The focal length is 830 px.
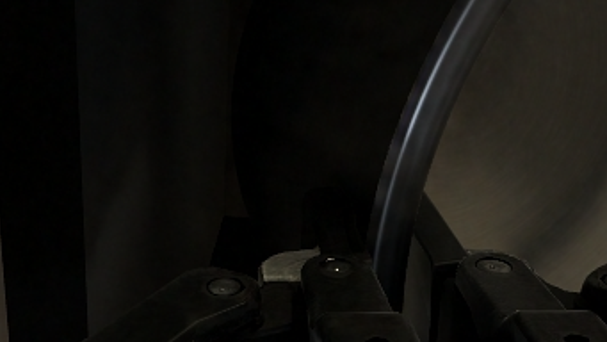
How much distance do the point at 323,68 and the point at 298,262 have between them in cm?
5.6

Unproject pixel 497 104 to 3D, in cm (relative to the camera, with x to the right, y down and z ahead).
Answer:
(6.7, -2.3, 29.7)

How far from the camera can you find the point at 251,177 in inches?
8.81

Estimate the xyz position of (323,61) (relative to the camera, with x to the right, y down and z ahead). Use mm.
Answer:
(4, -24, 185)

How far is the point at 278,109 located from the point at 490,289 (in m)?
0.090

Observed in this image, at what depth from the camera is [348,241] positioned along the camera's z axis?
146mm

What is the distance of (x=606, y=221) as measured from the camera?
323mm

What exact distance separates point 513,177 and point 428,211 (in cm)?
16.1

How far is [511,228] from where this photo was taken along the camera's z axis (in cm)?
32.2

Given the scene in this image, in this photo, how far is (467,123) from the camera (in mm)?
295

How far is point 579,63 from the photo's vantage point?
30.7cm

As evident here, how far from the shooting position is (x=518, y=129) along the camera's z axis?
1.001 ft

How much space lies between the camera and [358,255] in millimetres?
141

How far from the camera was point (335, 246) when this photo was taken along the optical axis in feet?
0.473

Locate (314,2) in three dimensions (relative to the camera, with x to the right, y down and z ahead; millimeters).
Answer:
(2, -38, 196)
